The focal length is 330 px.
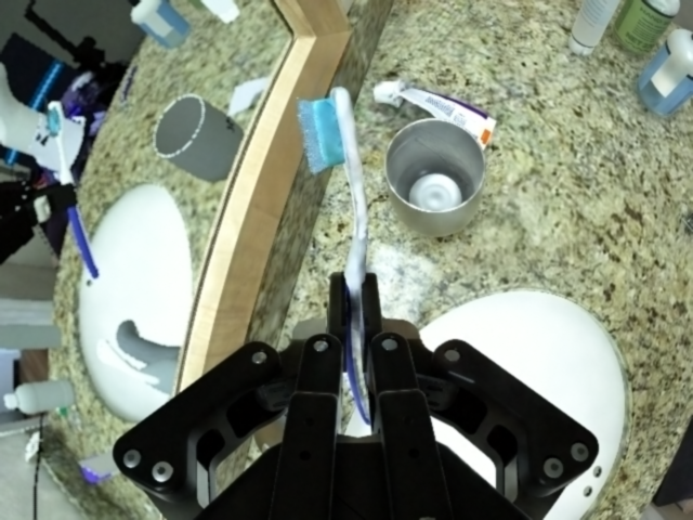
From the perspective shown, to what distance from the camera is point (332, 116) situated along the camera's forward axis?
9.6 cm

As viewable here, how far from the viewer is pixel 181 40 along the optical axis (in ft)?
0.479

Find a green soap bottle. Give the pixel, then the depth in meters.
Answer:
[642,28], 0.227 meters

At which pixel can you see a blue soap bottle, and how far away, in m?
(655,91), 0.238 m

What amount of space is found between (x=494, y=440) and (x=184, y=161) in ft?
0.707

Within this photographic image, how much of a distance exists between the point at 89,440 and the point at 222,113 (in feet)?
0.794

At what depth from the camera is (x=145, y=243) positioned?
0.176m

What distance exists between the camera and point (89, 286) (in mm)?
142

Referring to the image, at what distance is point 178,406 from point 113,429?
0.560 feet

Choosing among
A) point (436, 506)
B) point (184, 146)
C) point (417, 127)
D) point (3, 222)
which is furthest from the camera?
point (417, 127)

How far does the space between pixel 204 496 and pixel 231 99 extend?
0.750ft

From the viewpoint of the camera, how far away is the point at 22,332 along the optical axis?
10.4 centimetres

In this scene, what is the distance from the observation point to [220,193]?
23.0 cm

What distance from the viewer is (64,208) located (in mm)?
118

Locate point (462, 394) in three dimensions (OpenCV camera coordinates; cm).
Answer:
(4.0, 4.7, 10.3)

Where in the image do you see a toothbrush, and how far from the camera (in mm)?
(336,138), 99 mm

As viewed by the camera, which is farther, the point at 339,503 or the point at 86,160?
the point at 86,160

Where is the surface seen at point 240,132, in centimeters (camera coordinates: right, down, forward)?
(-8.0, -9.6, 22.9)

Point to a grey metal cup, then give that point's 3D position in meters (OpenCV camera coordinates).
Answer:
(429,159), at (0.084, -0.102, 0.320)

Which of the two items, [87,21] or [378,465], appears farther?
[87,21]

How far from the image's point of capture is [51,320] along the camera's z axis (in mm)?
121
